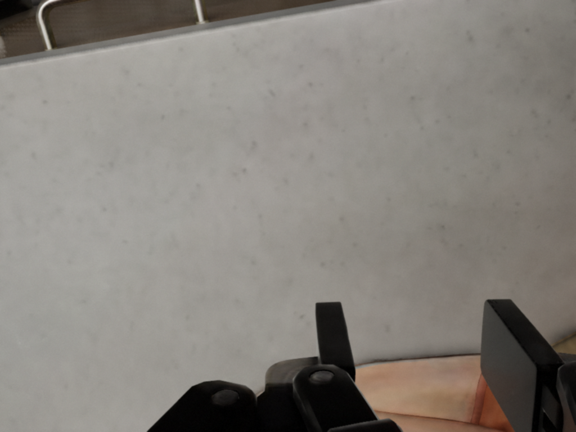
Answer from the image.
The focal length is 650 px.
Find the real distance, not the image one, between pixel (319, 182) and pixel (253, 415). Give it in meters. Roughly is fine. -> About 0.23 m.
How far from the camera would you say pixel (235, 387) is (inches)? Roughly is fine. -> About 5 in.
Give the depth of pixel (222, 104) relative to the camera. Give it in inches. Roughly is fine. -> About 13 in.
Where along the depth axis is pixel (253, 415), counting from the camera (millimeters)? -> About 118 mm.
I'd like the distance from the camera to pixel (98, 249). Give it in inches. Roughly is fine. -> About 14 in.
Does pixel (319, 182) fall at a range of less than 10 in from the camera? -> No.
